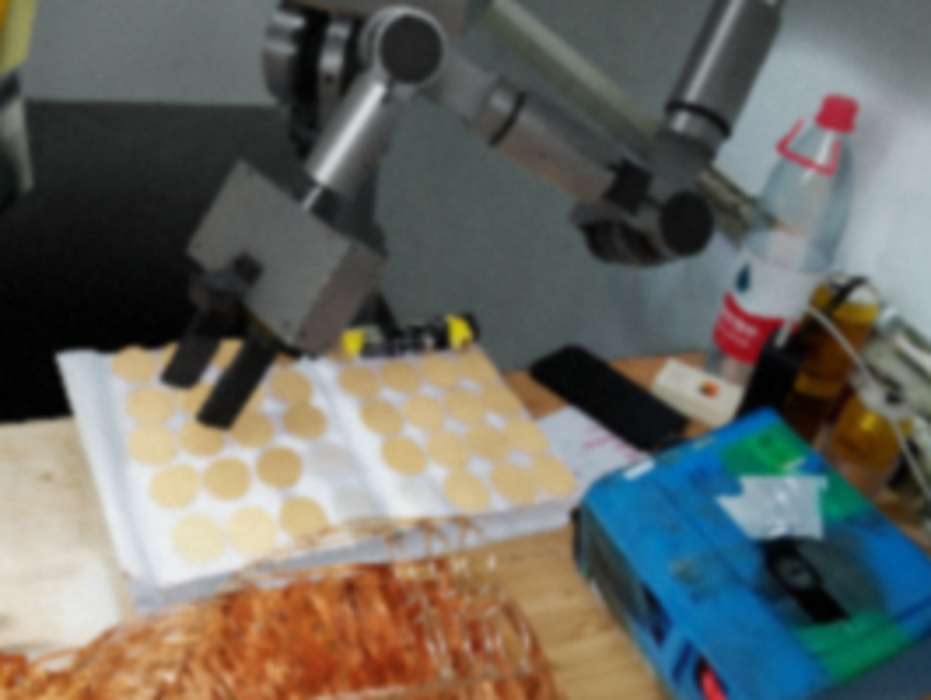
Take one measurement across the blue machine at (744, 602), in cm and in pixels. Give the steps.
Real size ~ 21.6 cm
Opposite edges: (651, 672), (874, 505)
Size in pixels = sqrt((874 - 651)**2 + (672 - 505)**2) = 279 px
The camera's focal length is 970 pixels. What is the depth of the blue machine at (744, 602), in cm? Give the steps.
Distance from the camera = focal length * real size / size in pixels = 970 * 21.6 / 279 = 75.1 cm
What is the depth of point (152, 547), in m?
0.693
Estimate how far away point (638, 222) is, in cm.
80.8
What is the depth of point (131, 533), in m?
0.688
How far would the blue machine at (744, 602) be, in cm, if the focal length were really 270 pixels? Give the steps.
Distance from the camera = focal length * real size / size in pixels = 270 * 21.6 / 279 = 20.9 cm
